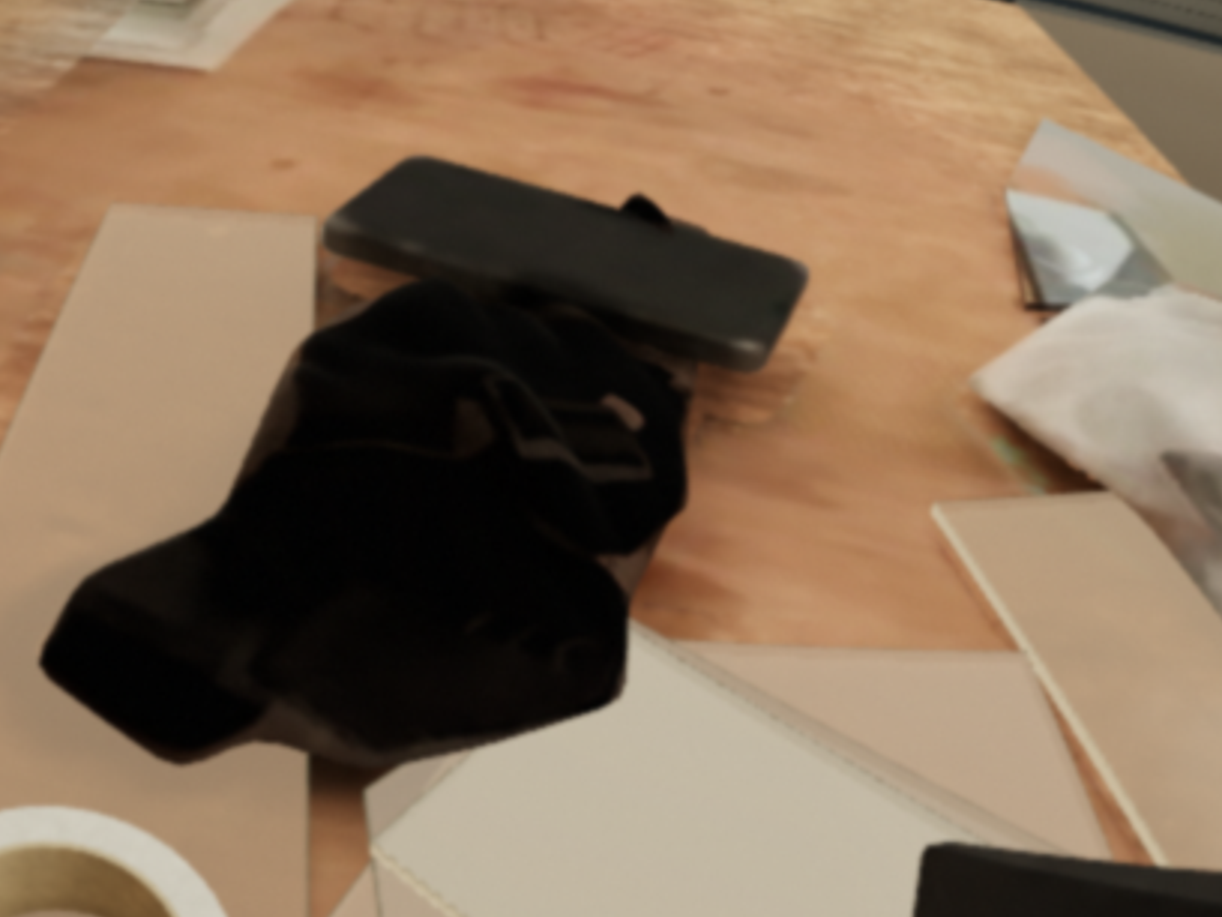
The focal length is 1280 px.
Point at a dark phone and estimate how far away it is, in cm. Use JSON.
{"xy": [717, 283], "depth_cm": 38.4}
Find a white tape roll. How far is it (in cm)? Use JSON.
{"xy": [40, 843], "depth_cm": 18.9}
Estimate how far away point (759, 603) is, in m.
0.300
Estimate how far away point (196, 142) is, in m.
0.507
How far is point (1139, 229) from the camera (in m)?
0.541
